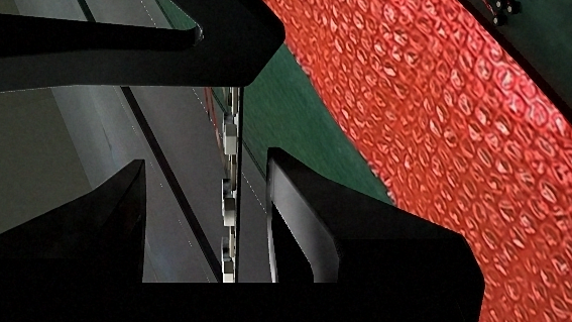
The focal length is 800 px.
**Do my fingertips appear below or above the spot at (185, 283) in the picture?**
above

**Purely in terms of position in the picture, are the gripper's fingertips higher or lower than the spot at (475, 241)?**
higher

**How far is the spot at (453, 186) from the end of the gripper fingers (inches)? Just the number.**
8.8

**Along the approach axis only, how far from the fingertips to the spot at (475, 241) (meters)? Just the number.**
0.141

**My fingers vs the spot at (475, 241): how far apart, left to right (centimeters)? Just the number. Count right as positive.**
12.6

